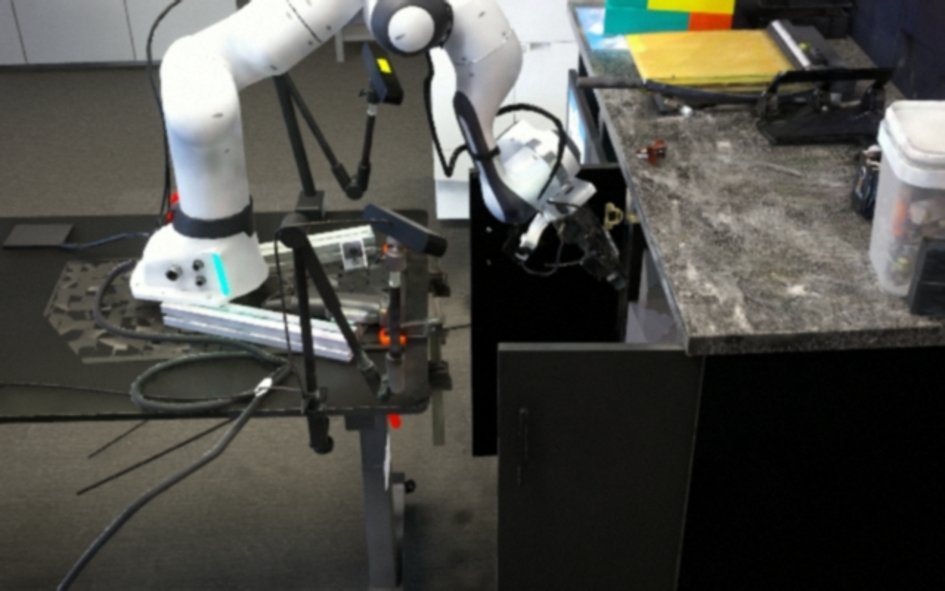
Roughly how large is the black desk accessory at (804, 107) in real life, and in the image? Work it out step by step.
True size ≈ 25.8 cm
Endpoints: (748, 109), (884, 105)
Size in the image = √((884 - 748)² + (109 - 105)²) = 136 px
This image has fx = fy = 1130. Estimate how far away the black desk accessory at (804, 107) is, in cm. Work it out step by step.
Distance from the camera = focal length · true size / size in the image = 1130 · 25.8 / 136 = 214.4 cm
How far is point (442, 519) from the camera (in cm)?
254.9
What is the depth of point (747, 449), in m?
1.795
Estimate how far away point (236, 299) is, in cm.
191.7
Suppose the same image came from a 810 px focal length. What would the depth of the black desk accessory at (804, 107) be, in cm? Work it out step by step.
Distance from the camera = focal length · true size / size in the image = 810 · 25.8 / 136 = 153.7 cm
